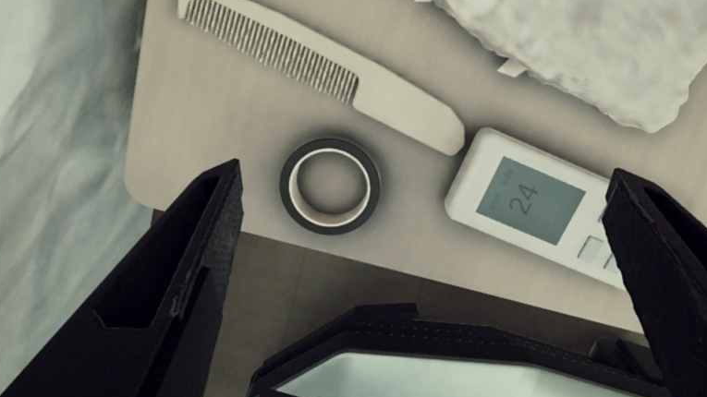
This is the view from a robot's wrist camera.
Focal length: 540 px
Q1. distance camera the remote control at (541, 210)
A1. 278 mm

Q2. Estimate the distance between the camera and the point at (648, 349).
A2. 780 mm

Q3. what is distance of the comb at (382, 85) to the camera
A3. 281 mm

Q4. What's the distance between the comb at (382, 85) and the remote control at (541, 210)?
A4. 106 mm

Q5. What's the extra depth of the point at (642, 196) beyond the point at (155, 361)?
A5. 33 mm

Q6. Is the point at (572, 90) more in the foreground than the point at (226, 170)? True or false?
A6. false

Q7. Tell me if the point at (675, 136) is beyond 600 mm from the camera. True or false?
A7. false

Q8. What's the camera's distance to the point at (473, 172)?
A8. 275 mm

